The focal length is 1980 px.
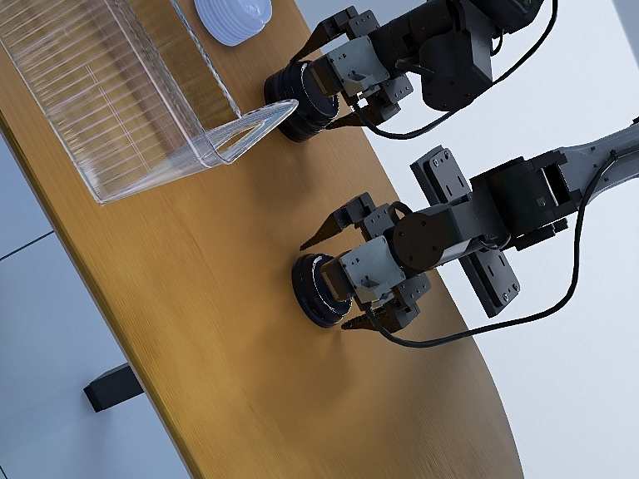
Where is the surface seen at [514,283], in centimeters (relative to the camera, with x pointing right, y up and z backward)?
(24.0, -5.4, -243.8)

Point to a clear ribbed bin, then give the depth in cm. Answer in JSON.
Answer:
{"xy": [125, 143], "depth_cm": 180.5}

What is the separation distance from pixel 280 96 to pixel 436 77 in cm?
21.1

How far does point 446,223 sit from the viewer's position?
6.258 feet

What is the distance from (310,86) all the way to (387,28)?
0.119 meters

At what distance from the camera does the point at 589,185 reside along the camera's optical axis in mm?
1961

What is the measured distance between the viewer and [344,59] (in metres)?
2.072

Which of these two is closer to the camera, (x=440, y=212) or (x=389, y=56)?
(x=440, y=212)

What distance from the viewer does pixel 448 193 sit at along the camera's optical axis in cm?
238.5

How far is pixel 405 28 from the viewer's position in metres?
2.092

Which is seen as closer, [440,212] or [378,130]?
[440,212]

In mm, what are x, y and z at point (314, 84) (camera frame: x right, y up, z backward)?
(-5, 171, -2184)

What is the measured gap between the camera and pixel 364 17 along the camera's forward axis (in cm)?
214.2

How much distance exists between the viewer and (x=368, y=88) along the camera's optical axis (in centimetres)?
212.2

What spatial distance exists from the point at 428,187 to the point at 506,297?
0.166 m

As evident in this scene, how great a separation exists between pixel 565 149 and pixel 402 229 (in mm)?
185

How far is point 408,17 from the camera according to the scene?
2.097m

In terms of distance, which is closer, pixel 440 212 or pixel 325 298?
pixel 440 212
